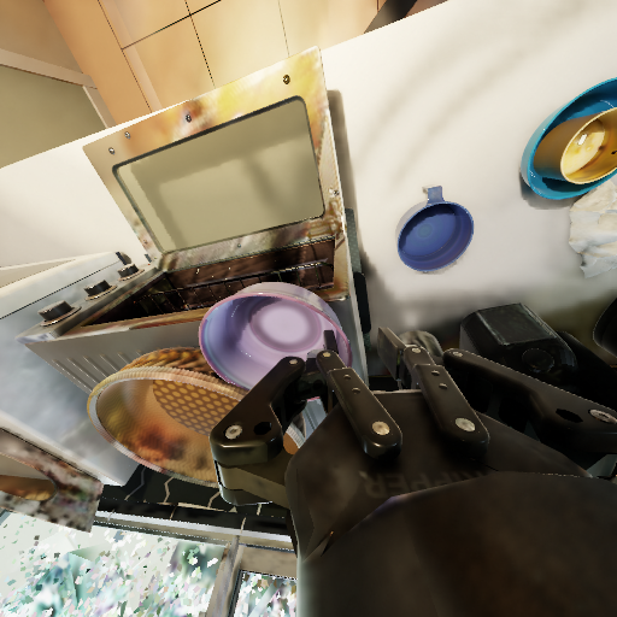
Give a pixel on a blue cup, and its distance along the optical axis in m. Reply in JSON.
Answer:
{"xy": [452, 227], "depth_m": 0.368}

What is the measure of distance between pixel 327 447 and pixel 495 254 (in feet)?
1.573

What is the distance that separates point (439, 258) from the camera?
38.0 centimetres

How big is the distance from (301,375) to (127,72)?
1666 millimetres

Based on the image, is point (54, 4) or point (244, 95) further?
point (54, 4)

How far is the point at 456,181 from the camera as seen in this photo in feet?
1.099

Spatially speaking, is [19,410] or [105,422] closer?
[105,422]

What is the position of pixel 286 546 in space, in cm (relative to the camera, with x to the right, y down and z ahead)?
(-4.3, 45.5, 41.9)

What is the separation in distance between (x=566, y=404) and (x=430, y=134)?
37.0 cm

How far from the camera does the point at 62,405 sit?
14.12 inches

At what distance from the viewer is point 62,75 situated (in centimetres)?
92.8

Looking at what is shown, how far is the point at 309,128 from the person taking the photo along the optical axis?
26.9 cm

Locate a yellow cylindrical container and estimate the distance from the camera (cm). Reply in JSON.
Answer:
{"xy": [562, 154], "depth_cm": 26.0}

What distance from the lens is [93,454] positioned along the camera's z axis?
0.396 meters

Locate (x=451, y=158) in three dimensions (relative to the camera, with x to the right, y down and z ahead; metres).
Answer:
(0.208, -0.219, 0.320)

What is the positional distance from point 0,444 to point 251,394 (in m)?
0.497

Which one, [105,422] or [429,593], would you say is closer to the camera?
[429,593]

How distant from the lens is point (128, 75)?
40.14 inches

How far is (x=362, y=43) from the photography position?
0.876 feet
